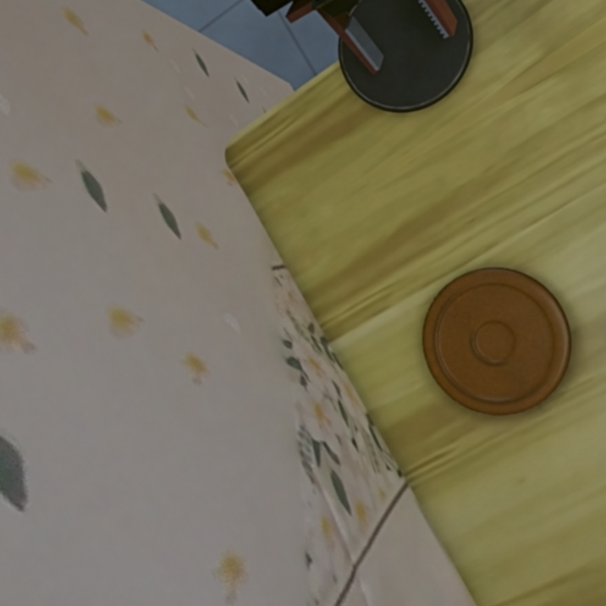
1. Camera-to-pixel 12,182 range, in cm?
Depth: 37.3 cm.
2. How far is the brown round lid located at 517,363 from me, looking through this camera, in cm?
Around 54.8 cm.
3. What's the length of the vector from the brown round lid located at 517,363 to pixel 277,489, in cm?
Around 23.3 cm.
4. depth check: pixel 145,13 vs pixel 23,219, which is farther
Pixel 145,13, by depth.
